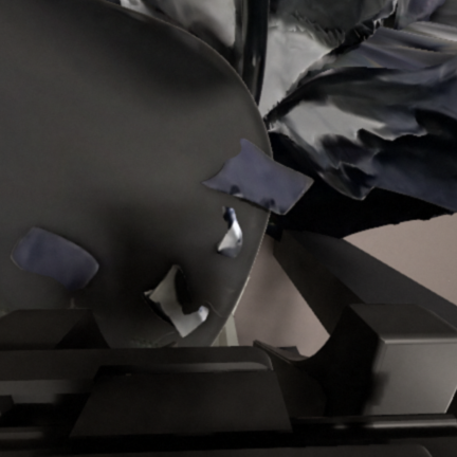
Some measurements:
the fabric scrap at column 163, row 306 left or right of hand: Left.
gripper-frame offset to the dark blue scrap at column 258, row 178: 4 centimeters right, then 11 centimeters up, then 8 centimeters forward.
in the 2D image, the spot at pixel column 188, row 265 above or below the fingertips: Above.
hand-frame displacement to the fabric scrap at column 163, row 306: 6 centimeters left, then 3 centimeters down, then 7 centimeters forward.
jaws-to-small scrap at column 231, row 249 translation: 2 centimeters right, then 4 centimeters up, then 8 centimeters forward.
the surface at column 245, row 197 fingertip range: 12 centimeters.
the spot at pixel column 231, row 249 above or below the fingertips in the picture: Above.
